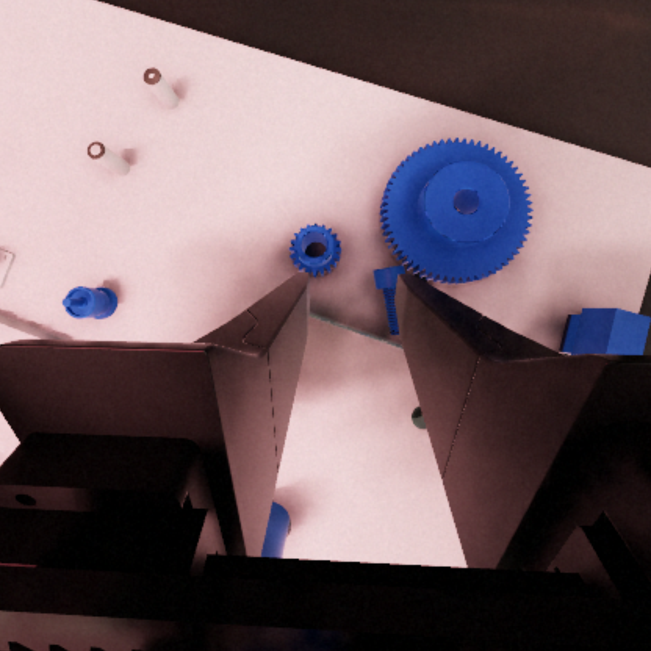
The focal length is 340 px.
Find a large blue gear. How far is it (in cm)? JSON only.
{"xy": [487, 222], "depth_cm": 13.3}
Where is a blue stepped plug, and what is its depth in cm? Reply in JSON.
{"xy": [99, 296], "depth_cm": 14.6}
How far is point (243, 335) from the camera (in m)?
0.066
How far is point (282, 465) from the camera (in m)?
0.135
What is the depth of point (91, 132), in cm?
16.5
